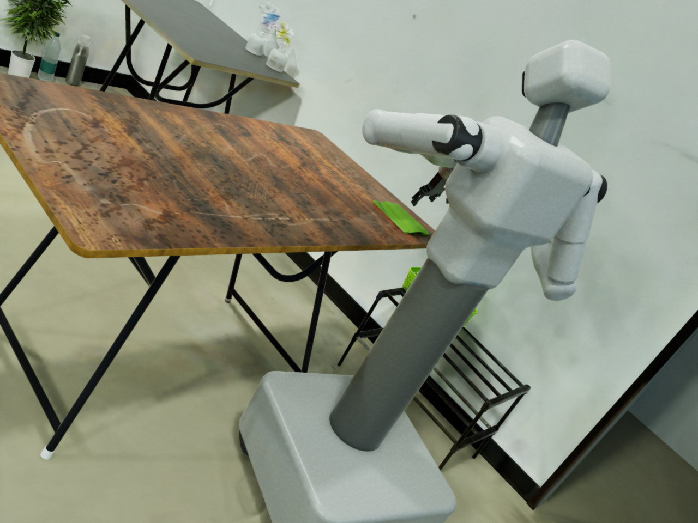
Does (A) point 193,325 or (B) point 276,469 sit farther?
(A) point 193,325

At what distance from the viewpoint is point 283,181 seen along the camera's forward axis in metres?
1.822

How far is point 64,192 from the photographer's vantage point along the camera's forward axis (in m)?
1.247

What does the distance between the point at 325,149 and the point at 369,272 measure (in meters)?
0.714

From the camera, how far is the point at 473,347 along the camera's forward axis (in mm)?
2474

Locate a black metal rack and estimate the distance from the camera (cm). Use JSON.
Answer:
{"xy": [490, 403], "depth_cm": 205.3}

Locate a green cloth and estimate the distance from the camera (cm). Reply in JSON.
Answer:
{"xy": [403, 225], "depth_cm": 196.0}

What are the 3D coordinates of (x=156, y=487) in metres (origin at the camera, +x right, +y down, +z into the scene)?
(-0.506, 0.593, 1.676)

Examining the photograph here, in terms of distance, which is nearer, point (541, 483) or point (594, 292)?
point (594, 292)

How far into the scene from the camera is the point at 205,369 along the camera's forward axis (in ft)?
7.024

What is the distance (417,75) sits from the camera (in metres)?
2.577

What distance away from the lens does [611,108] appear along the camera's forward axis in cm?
210.6

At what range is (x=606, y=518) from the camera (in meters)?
2.499

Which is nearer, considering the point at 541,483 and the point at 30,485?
the point at 30,485

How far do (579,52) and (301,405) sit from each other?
115.1cm

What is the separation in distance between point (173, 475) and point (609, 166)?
165.6 centimetres

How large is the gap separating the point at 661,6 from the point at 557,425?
1.426 meters

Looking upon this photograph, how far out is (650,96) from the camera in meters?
2.026

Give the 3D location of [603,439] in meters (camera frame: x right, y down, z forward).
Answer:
(1.205, 0.842, 3.021)
